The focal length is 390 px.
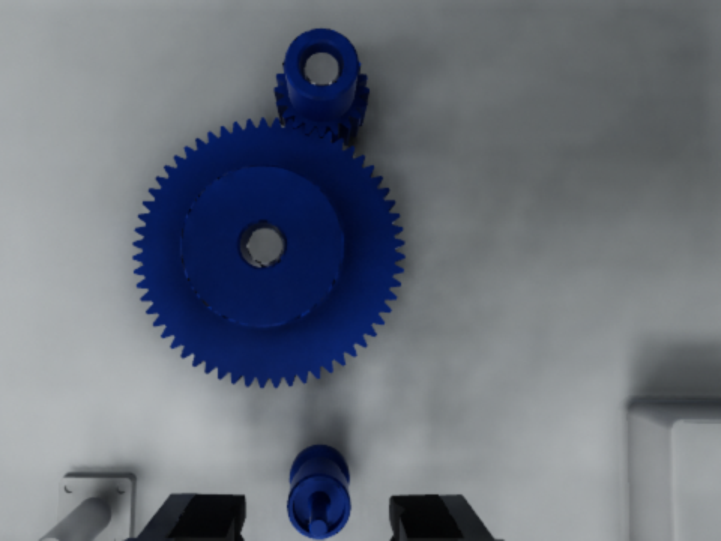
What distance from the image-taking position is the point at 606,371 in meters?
0.104

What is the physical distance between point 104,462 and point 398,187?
3.96 inches

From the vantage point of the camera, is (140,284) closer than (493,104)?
Yes

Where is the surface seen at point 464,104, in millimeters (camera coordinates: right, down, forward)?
(27, -44, 104)

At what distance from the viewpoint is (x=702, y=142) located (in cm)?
11.0

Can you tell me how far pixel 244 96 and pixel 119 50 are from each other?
35 millimetres

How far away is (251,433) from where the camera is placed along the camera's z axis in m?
0.094

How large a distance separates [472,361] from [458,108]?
0.065 meters

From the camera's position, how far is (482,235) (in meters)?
0.103

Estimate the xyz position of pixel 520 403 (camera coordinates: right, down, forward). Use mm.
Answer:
(40, 33, 101)

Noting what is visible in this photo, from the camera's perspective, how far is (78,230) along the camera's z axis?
0.304ft

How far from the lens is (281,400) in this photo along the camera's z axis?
0.313ft

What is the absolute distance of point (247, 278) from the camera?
7.6 centimetres

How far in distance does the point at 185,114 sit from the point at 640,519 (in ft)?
0.489

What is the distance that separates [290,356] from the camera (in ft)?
0.284

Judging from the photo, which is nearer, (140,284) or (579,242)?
(140,284)

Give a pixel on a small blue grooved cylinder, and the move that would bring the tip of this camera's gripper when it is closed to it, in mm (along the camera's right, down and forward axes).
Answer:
[319,502], offset (1, -6, -2)
